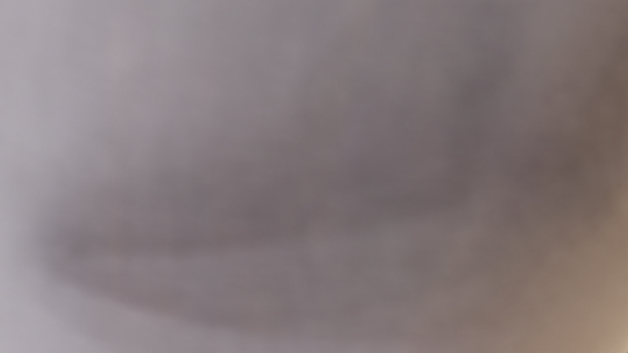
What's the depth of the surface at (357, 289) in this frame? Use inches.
4.6 in
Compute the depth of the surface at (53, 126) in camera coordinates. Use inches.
4.1 in
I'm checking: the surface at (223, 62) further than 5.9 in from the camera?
No
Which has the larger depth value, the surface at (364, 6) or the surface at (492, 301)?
The surface at (492, 301)
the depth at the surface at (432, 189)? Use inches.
4.1 in
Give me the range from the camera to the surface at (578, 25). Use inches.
3.5 in
